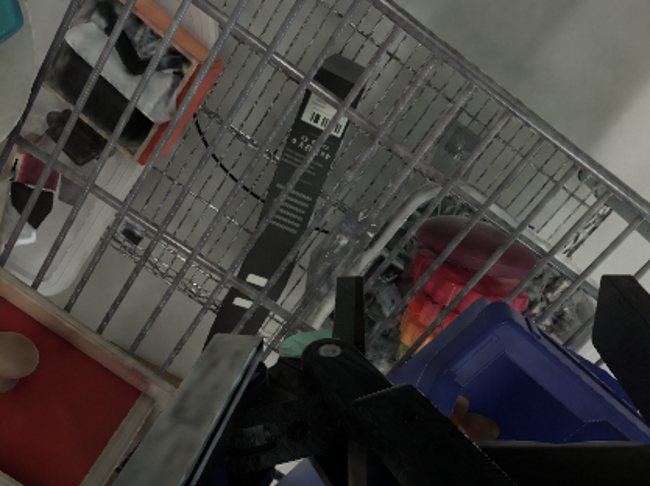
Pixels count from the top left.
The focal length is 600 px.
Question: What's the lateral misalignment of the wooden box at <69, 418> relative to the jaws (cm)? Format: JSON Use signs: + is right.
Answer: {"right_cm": -17}

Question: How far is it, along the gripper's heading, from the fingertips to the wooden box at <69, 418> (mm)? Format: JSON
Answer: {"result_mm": 72}

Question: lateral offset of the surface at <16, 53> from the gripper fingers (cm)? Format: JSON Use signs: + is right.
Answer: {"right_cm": -17}

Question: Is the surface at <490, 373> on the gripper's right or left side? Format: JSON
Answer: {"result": "right"}

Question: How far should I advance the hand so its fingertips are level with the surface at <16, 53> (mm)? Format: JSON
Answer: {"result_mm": 104}

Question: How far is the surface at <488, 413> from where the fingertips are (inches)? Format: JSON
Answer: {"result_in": 7}

